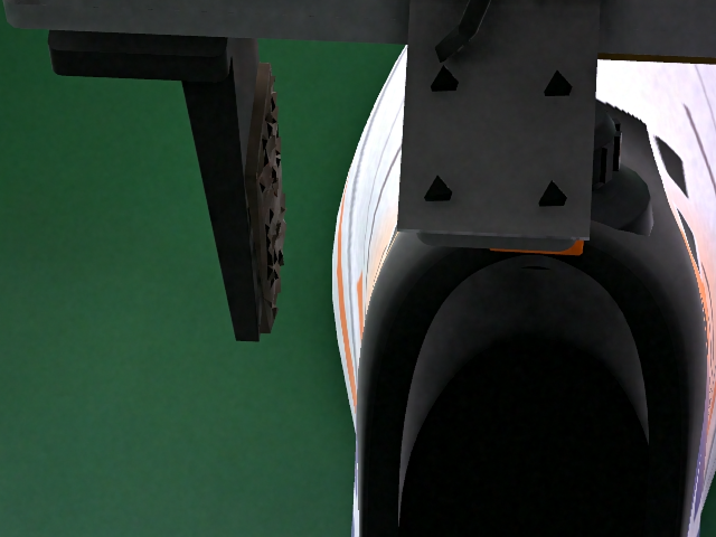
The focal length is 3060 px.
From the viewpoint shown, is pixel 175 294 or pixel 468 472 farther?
pixel 175 294

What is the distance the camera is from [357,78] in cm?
75.5

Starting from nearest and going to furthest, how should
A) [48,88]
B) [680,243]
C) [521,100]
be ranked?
1. [521,100]
2. [680,243]
3. [48,88]

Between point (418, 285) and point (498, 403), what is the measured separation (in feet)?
0.26

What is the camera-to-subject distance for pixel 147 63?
18.14 inches

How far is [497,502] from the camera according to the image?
61.6 centimetres

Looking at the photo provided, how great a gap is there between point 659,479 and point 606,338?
49 millimetres

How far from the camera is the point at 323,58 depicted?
75.9 centimetres

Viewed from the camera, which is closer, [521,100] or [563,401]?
[521,100]

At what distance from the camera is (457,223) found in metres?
0.43

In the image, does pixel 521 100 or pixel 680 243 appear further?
pixel 680 243

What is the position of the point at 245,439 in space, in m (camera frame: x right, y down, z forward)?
(-0.026, 0.039, 0.695)

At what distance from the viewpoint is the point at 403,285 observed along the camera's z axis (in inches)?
21.90

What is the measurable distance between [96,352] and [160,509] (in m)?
0.05

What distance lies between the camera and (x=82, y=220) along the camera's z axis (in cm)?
73.2

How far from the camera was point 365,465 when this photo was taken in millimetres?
557

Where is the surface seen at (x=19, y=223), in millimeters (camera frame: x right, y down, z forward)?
(-81, -11, 732)

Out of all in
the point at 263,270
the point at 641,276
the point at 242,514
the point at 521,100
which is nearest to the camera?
the point at 521,100

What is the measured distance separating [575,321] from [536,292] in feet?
0.07

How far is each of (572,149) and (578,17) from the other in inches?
0.76

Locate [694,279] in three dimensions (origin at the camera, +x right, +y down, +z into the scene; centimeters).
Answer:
(6.4, 0.2, 58.4)

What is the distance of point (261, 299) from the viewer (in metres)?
0.52

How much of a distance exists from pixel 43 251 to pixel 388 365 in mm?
191
